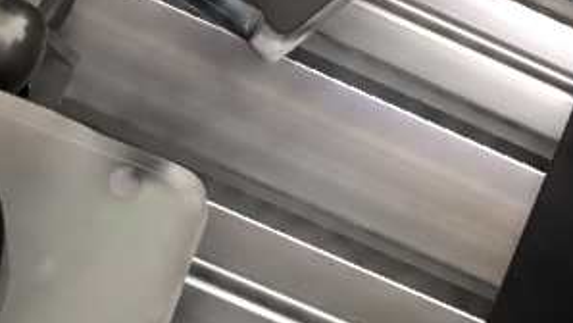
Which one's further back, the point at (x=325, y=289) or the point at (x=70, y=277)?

the point at (x=325, y=289)

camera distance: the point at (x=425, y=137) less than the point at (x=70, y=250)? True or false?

false

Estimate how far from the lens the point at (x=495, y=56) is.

roughly 0.286 m

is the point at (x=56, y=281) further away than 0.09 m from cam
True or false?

true

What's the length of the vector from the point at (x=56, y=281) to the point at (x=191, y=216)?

roughly 0.026 m

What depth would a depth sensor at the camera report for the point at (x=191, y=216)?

roughly 0.204 m

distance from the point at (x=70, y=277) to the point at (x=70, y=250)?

roughly 0.005 m

